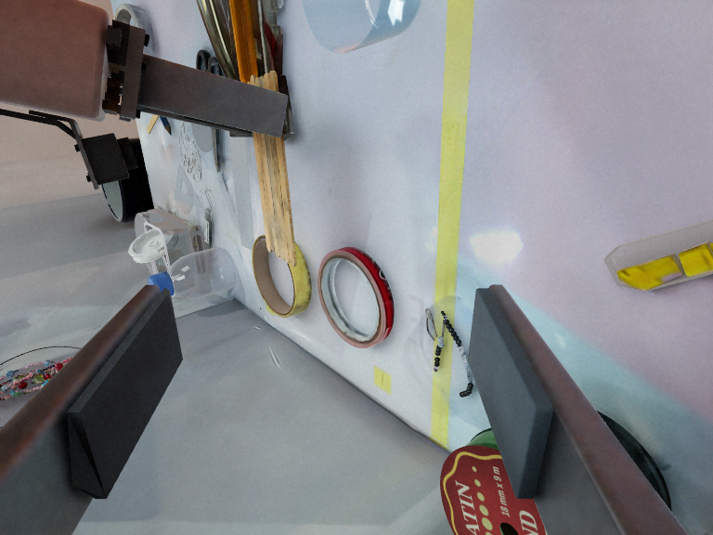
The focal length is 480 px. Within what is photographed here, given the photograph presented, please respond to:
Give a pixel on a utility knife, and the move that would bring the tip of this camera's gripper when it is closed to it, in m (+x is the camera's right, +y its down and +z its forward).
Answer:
(655, 259), offset (0.137, -0.018, 0.086)

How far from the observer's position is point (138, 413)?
9.9 centimetres

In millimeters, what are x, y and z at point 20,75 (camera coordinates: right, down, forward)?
(-126, -72, 181)

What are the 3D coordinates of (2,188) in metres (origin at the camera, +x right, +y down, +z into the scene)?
(-1.075, -0.241, 1.458)

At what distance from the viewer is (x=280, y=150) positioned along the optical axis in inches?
10.81

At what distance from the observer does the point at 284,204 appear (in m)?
0.288

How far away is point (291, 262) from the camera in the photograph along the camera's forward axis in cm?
29.7

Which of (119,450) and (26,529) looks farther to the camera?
(119,450)

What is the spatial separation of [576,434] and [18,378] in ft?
1.679

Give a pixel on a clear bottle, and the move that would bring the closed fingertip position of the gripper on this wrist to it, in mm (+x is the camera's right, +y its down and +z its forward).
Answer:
[201,275], offset (-173, -5, 440)

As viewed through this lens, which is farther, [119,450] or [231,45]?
[231,45]

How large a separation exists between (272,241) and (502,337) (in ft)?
0.816

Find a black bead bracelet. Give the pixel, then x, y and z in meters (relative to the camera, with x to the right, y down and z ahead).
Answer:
[463, 395], at (0.073, 0.087, 0.328)

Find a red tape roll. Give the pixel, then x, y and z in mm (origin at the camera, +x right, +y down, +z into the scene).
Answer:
(347, 329), at (-8, 53, 414)

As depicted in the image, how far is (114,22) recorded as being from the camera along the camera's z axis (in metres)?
0.200

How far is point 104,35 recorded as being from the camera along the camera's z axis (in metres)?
0.190

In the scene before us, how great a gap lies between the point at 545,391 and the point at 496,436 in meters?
0.023

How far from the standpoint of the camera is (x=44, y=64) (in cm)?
18.2

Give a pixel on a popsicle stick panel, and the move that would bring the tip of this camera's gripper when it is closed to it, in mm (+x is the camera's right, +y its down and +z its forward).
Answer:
(270, 176), offset (-46, -71, 181)

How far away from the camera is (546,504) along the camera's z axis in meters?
0.081

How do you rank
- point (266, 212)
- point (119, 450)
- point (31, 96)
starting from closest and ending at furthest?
1. point (119, 450)
2. point (31, 96)
3. point (266, 212)

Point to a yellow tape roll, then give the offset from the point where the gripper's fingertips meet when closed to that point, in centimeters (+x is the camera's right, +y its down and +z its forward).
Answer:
(260, 250), offset (-9.2, -3.2, 37.7)

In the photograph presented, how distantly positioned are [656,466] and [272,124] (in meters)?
0.263
